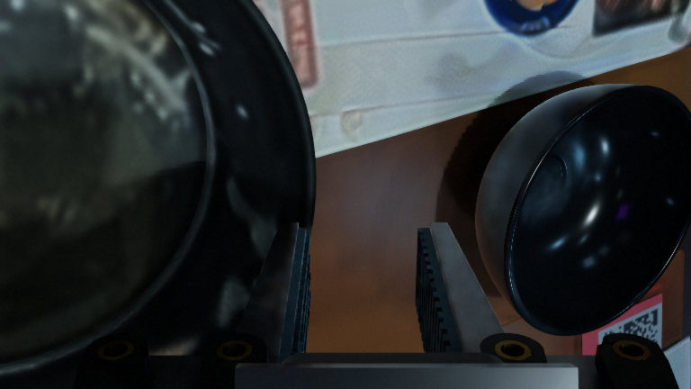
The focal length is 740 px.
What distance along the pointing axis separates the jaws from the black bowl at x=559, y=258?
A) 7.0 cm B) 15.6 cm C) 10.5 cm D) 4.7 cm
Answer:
B) 15.6 cm
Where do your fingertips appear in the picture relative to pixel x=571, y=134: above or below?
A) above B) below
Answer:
B) below
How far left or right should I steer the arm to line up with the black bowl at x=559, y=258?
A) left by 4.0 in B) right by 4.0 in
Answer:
B) right by 4.0 in
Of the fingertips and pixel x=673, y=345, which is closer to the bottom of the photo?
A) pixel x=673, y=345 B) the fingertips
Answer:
A) pixel x=673, y=345
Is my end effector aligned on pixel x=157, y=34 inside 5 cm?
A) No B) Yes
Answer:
A) No
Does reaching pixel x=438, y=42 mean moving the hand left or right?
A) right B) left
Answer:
A) right
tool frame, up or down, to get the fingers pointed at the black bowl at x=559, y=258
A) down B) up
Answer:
A) down
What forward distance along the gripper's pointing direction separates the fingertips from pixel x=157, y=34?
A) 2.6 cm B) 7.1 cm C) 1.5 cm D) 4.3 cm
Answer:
B) 7.1 cm
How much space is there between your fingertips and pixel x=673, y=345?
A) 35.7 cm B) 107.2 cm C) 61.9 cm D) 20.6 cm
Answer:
A) 35.7 cm
